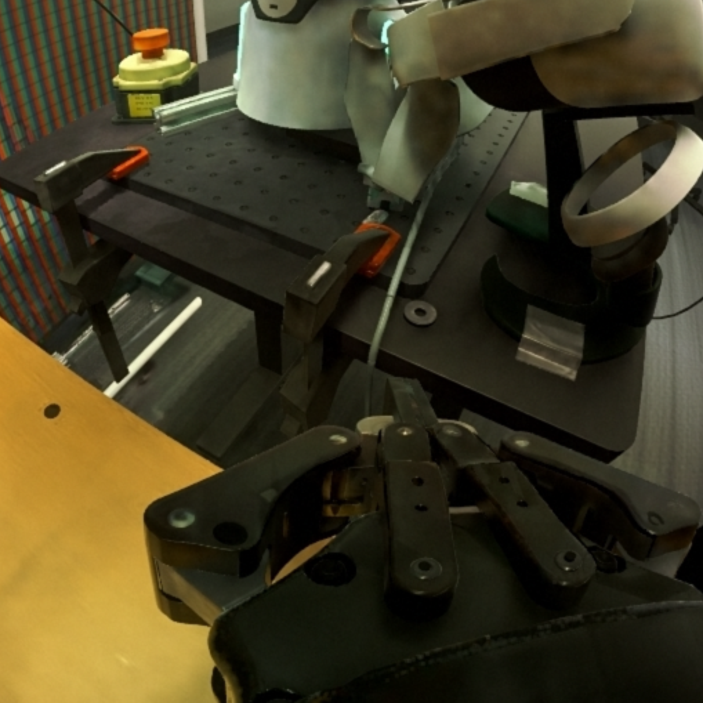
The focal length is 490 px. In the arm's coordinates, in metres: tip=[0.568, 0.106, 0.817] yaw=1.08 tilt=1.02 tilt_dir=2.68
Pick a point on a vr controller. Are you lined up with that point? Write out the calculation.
Vr controller: at (624, 223)
Going straight down, the gripper lands at: (317, 647)
Gap right in the image ~ 0.107 m
Gap up in the image ~ 0.071 m
Image right, in the arm's axes = (cos(yaw), sin(yaw)) = (cos(1.08), sin(1.08)) = (0.471, 0.882)
Image up, in the arm's axes = (-sin(yaw), cos(yaw)) = (-0.882, 0.471)
Move = gap right * image right + gap up * image up = 0.107 * (0.471, 0.882) + 0.071 * (-0.882, 0.471) = (-0.012, 0.128) m
New position = tip + move = (0.568, 0.106) + (-0.012, 0.128) = (0.556, 0.234) m
Length of the move = sqrt((-0.012)**2 + 0.128**2) = 0.129 m
Lined up (within 0.02 m)? 0.129 >= 0.02, so no
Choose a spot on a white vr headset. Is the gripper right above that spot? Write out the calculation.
White vr headset: at (616, 8)
Going straight down, the gripper lands at: (317, 647)
Gap right in the image ~ 0.085 m
Gap up in the image ~ 0.095 m
Image right, in the arm's axes = (cos(yaw), sin(yaw)) = (cos(1.08), sin(1.08)) = (0.471, 0.882)
Image up, in the arm's axes = (-sin(yaw), cos(yaw)) = (-0.882, 0.471)
Move = gap right * image right + gap up * image up = 0.085 * (0.471, 0.882) + 0.095 * (-0.882, 0.471) = (-0.044, 0.120) m
New position = tip + move = (0.568, 0.106) + (-0.044, 0.120) = (0.524, 0.226) m
Length of the move = sqrt((-0.044)**2 + 0.120**2) = 0.128 m
Lined up (within 0.02 m)? 0.128 >= 0.02, so no
